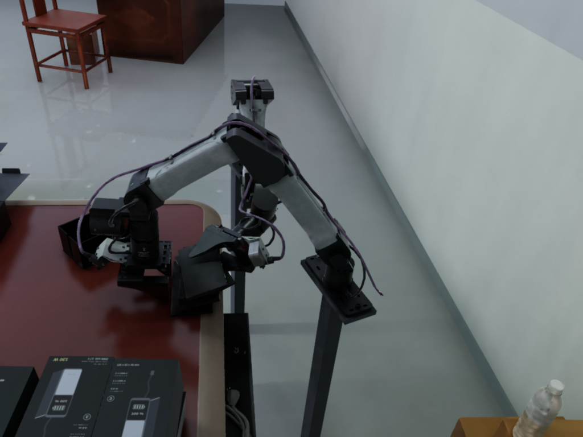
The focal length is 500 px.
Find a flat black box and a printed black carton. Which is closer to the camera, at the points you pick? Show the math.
Flat black box: pixel (189, 304), depth ≈ 106.6 cm
Printed black carton: pixel (60, 391), depth ≈ 74.2 cm
Compare the depths: 74.2 < 106.6
Closer to the camera: printed black carton
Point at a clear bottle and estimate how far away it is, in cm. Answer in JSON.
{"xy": [529, 424], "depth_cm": 119.8}
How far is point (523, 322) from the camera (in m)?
1.723
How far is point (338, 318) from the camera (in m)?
1.202
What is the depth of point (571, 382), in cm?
150.1
